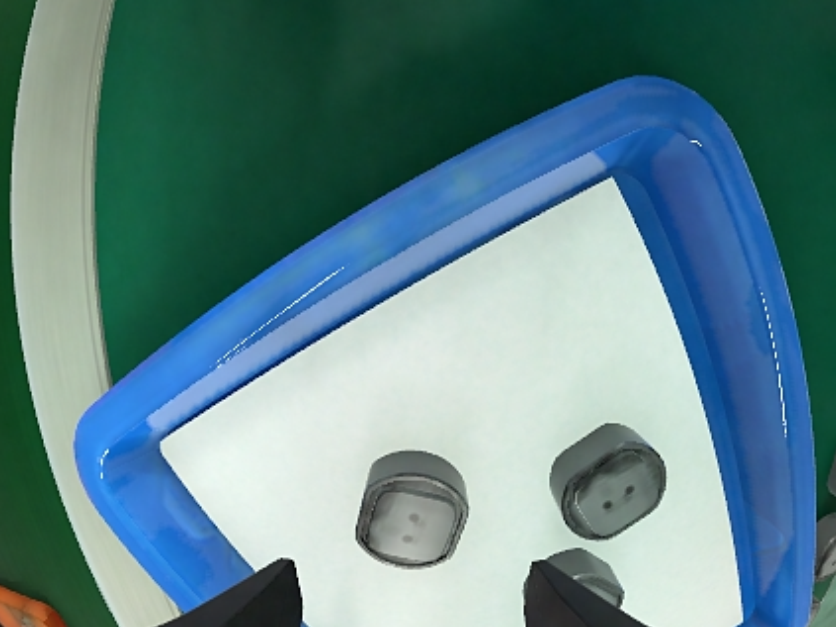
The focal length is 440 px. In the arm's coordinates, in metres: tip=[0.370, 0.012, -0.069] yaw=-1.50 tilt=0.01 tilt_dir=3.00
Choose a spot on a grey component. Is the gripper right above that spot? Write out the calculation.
Grey component: at (400, 515)
Where the gripper would land: (414, 534)
Error right in the picture ~ -0.004 m
Error up in the picture ~ 0.005 m
Picture right, in the arm's axes = (cos(yaw), sin(yaw)) = (cos(-1.50), sin(-1.50)) = (0.071, -0.997)
Picture up, in the arm's axes = (-sin(yaw), cos(yaw)) = (0.997, 0.071)
Move = error right * picture right + error up * picture up = -0.004 * (0.071, -0.997) + 0.005 * (0.997, 0.071) = (0.005, 0.004) m
New position = tip + move = (0.370, 0.012) + (0.005, 0.004) = (0.375, 0.016) m
Length of the move = sqrt(0.005**2 + 0.004**2) = 0.006 m
Lined up (within 0.02 m)? 0.006 < 0.02, so yes
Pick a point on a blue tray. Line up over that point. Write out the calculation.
Blue tray: at (338, 279)
Where the gripper would land: (414, 534)
Error right in the picture ~ -0.013 m
Error up in the picture ~ 0.057 m
Picture right, in the arm's axes = (cos(yaw), sin(yaw)) = (cos(-1.50), sin(-1.50)) = (0.071, -0.997)
Picture up, in the arm's axes = (-sin(yaw), cos(yaw)) = (0.997, 0.071)
Move = error right * picture right + error up * picture up = -0.013 * (0.071, -0.997) + 0.057 * (0.997, 0.071) = (0.056, 0.017) m
New position = tip + move = (0.370, 0.012) + (0.056, 0.017) = (0.426, 0.029) m
Length of the move = sqrt(0.056**2 + 0.017**2) = 0.059 m
Lined up before the move (within 0.02 m)? 0.059 >= 0.02, so no
